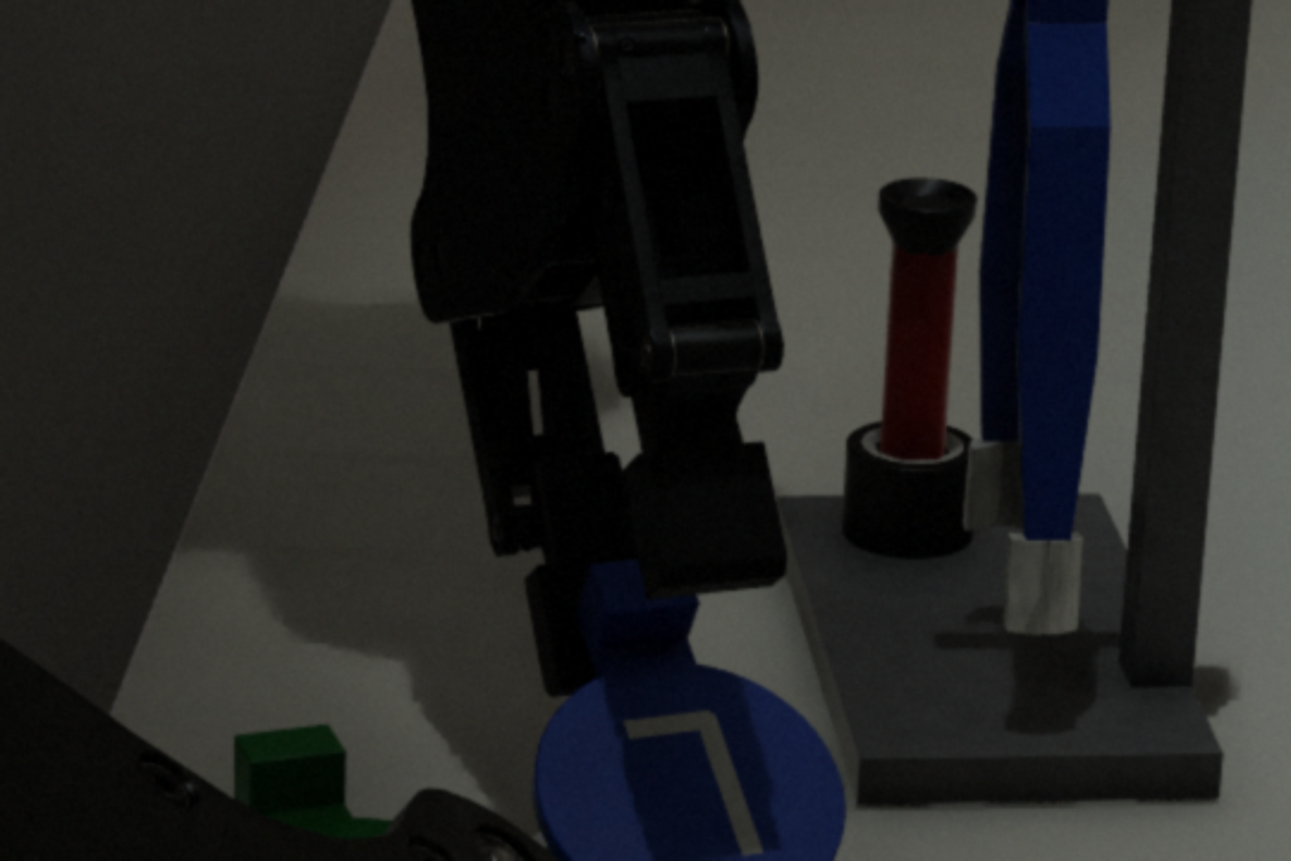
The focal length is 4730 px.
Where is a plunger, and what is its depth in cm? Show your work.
Location: (931, 264)
Edges: (927, 179), (927, 458)
Apparent span = 458 - 179 = 279 px
Real span ~ 4.6 cm
Depth = focal length * real span / apparent span = 4730 * 4.6 / 279 = 78.0 cm
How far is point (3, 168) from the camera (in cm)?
116.9
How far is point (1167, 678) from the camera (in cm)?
73.8
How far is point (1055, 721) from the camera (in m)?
0.726
